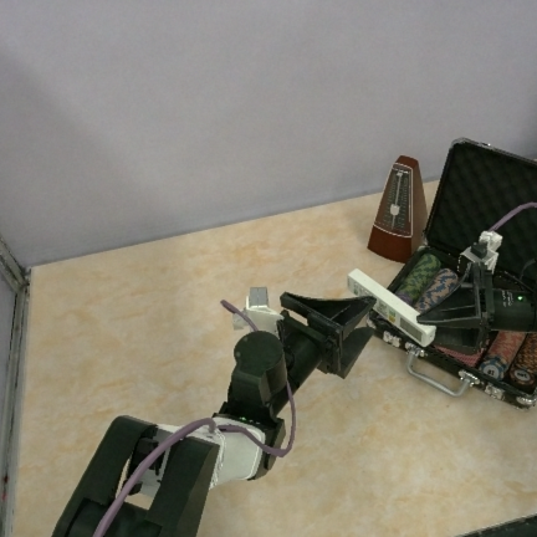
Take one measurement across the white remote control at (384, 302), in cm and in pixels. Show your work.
True span ≈ 15.0 cm
Edge pixels: (347, 274), (433, 339)
Apparent span = √((433 − 347)² + (339 − 274)²) = 108 px
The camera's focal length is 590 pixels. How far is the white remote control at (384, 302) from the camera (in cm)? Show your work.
Depth = focal length × true span / apparent span = 590 × 15.0 / 108 = 81.9 cm
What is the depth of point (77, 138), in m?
1.055
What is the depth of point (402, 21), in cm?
103.6
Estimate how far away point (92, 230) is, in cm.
121.6
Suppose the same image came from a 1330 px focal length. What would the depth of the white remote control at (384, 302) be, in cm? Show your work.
Depth = focal length × true span / apparent span = 1330 × 15.0 / 108 = 184.7 cm
